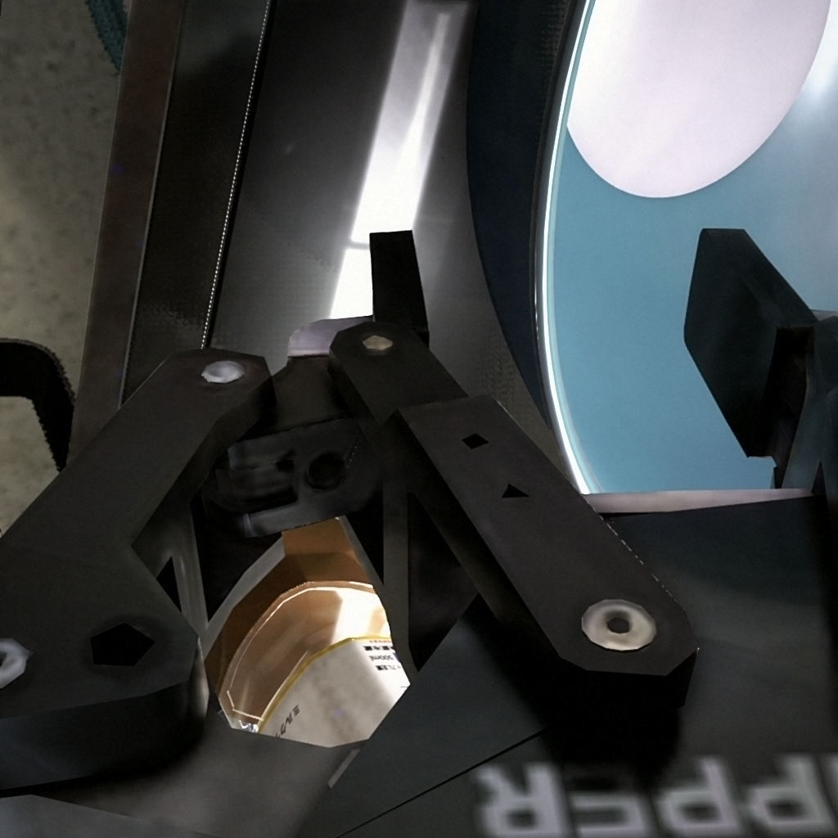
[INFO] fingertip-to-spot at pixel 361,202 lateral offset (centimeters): left: 3.2
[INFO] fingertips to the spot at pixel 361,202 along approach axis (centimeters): 14.5
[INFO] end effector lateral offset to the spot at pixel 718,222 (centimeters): right: 10.1
